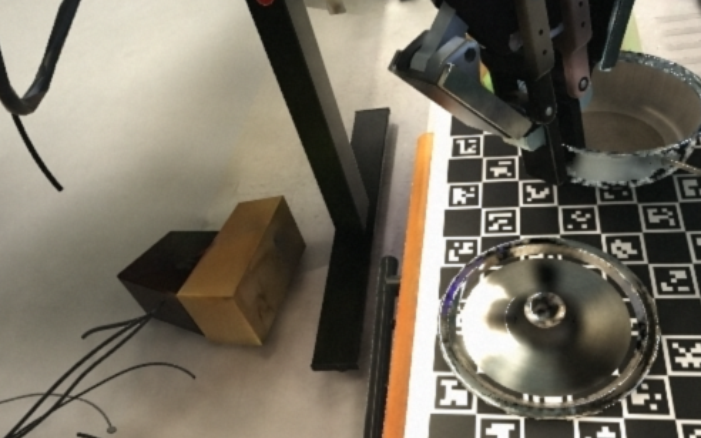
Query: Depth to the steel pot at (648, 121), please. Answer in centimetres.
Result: In camera coordinates, the steel pot at (648, 121) has a depth of 36.9 centimeters.
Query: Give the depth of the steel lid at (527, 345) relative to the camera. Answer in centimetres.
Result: Judging by eye, the steel lid at (527, 345) is 29.8 centimeters from the camera.
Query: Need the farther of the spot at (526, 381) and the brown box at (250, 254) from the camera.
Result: From the camera's viewpoint, the farther of the spot at (526, 381) and the brown box at (250, 254) is the brown box at (250, 254).
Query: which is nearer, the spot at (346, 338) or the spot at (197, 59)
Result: When the spot at (346, 338) and the spot at (197, 59) are compared by distance to the camera, the closer is the spot at (346, 338).
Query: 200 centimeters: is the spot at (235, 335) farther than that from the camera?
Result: no
